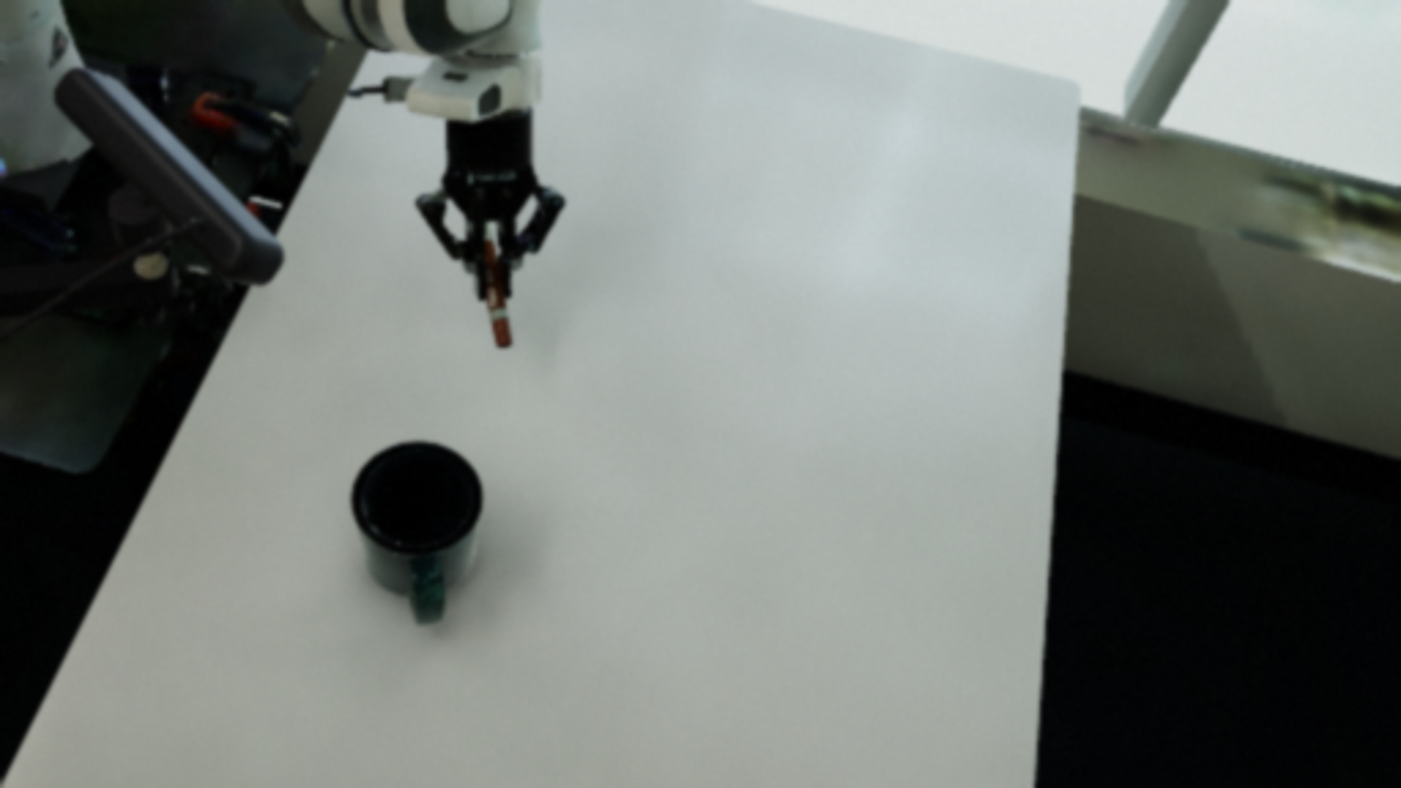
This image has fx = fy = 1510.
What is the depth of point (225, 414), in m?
1.348
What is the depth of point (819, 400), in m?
1.451
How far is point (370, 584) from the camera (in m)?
1.280
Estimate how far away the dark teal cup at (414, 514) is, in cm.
128.9
